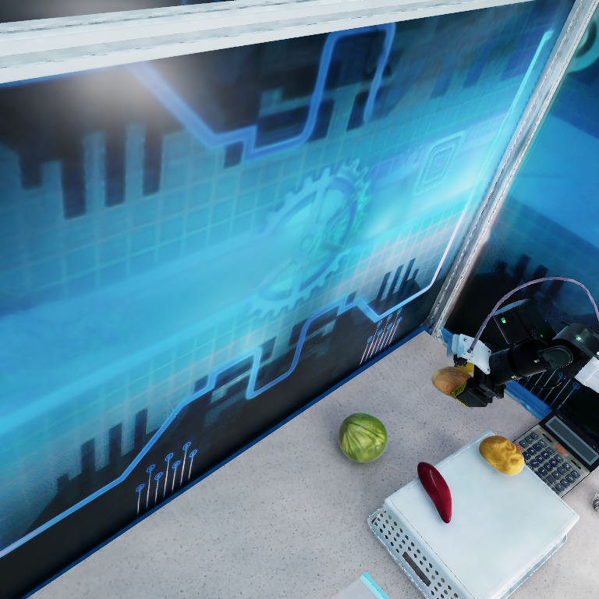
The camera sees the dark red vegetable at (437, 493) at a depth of 111.9 centimeters.
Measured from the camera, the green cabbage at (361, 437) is 122.7 centimeters away.
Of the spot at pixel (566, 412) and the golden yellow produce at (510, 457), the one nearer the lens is the golden yellow produce at (510, 457).
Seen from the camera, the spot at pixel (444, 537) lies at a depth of 109.3 centimeters.
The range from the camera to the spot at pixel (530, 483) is 121.6 centimeters.
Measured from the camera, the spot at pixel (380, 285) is 127.2 centimeters away.
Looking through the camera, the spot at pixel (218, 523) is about 111.9 centimeters away.
